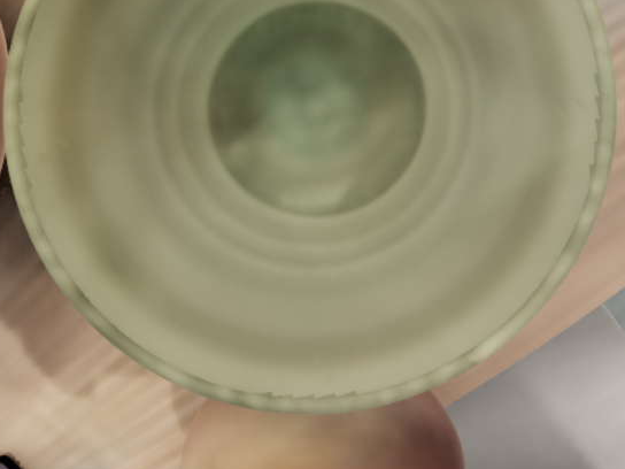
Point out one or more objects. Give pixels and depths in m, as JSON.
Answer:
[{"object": "green cup", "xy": [319, 7], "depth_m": 0.124}]

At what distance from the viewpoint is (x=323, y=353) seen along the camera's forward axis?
78mm

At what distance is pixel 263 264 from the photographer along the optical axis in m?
0.102

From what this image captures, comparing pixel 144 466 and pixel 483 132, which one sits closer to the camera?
pixel 483 132

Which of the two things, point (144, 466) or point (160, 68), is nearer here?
point (160, 68)

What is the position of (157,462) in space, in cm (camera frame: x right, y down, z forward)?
(-5.9, 8.5, 17.0)

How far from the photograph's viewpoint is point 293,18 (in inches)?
4.96

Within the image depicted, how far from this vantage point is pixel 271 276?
9.8 cm

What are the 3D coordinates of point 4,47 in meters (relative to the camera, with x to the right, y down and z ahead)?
(-0.084, -0.052, 0.114)

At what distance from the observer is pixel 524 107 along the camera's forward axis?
0.074 metres

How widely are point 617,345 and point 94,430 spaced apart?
39.4cm

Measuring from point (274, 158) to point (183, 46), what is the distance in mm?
45

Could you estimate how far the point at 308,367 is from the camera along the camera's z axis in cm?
7.5

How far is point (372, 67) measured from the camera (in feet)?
0.422

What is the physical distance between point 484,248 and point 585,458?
36.7cm

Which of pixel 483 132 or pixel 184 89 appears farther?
pixel 184 89

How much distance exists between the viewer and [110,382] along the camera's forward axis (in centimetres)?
16.1

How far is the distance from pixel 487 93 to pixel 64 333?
0.149 metres
